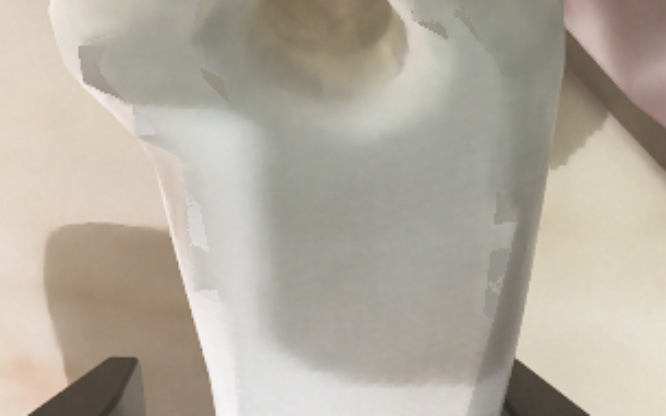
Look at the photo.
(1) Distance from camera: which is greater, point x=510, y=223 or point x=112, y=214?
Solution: Point x=112, y=214.
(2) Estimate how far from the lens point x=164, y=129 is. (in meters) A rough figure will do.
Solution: 0.10 meters.
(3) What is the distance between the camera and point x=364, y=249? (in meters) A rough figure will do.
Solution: 0.11 meters.
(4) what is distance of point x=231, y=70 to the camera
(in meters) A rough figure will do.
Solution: 0.09 meters.
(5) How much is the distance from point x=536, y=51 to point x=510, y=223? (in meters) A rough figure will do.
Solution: 0.02 meters.
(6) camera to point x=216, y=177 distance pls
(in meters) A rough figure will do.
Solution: 0.10 meters.
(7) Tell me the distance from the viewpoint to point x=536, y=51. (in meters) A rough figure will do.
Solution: 0.09 meters.
